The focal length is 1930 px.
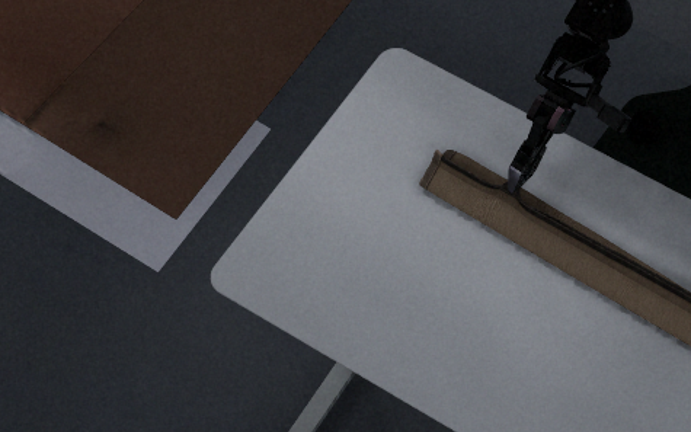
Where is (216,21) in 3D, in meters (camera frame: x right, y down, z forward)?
(-0.305, -0.459, 4.562)

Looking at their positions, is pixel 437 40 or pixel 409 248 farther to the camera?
pixel 437 40

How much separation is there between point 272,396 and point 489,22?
3.478ft

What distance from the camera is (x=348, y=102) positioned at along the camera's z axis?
11.544ft

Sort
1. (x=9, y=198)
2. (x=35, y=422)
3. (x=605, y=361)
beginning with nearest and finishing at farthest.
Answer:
(x=605, y=361)
(x=35, y=422)
(x=9, y=198)

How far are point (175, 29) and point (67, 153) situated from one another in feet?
1.320

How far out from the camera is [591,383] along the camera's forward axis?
3.221 m

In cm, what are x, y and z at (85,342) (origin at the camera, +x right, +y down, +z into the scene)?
(-56.2, 27.3, 418.3)

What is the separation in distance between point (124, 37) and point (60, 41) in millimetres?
150

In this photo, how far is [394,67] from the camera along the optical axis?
11.650 feet

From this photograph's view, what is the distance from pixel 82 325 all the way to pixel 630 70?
137.6 centimetres

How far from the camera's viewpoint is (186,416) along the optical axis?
4089 mm

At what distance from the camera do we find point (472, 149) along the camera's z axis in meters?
3.457

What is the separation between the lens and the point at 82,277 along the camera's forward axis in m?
4.260

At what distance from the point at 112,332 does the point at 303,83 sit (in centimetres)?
74.5

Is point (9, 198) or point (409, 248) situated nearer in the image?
point (409, 248)

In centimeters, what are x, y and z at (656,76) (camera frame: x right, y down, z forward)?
(71.6, -32.1, 443.5)

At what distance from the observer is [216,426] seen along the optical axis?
407.4 cm

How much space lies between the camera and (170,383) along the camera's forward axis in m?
4.127

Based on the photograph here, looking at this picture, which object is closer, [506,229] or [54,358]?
[506,229]

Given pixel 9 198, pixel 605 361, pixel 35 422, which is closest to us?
pixel 605 361

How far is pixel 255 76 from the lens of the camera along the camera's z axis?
4.483 m

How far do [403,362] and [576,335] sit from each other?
0.976 ft
